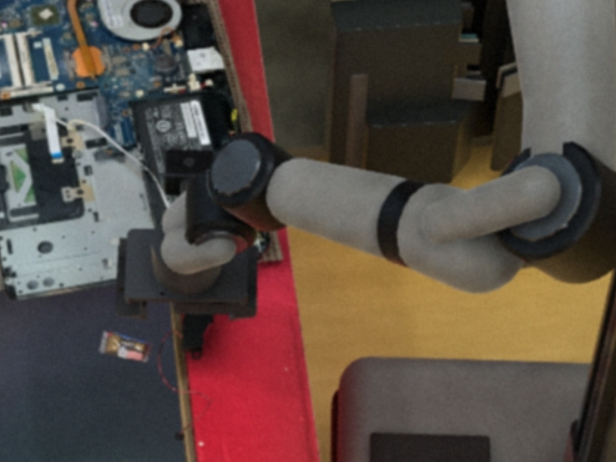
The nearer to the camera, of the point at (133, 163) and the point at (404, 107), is the point at (133, 163).
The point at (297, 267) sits 3.04 m from the camera.
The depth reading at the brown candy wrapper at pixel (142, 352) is 1.87 m.
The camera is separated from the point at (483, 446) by 2.62 m.
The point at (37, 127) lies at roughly 2.03 m from the camera.
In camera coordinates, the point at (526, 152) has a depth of 1.46 m.
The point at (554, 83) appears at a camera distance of 1.47 m.
